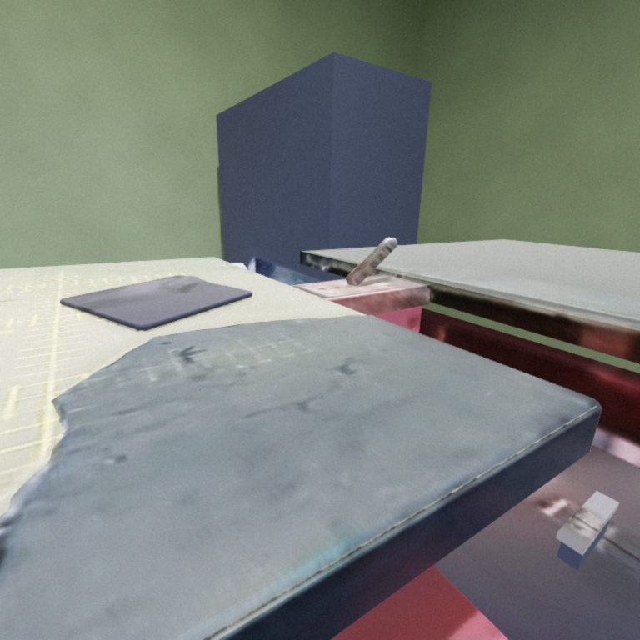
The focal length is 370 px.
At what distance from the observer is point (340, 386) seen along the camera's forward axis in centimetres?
12.7

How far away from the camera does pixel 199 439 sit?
97 millimetres

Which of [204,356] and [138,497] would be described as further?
[204,356]

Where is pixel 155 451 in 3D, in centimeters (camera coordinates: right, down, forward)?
(-4.1, 3.3, 9.2)

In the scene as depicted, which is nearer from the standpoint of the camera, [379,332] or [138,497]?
[138,497]

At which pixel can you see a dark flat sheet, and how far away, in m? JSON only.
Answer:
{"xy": [160, 308], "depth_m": 0.209}

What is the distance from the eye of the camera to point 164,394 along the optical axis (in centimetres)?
11.9

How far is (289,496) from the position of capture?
7.9cm

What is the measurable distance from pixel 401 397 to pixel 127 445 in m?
0.080

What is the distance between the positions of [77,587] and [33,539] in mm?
16

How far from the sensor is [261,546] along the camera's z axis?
6.7 cm

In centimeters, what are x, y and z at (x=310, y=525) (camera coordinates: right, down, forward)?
(-0.2, 4.0, 7.2)

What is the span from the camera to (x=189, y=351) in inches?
6.09

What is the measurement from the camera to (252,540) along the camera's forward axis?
68 mm

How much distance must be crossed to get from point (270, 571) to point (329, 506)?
0.018 meters

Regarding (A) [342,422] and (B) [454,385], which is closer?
(A) [342,422]

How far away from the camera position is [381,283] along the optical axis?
1.039 ft

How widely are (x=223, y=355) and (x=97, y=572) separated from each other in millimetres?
94
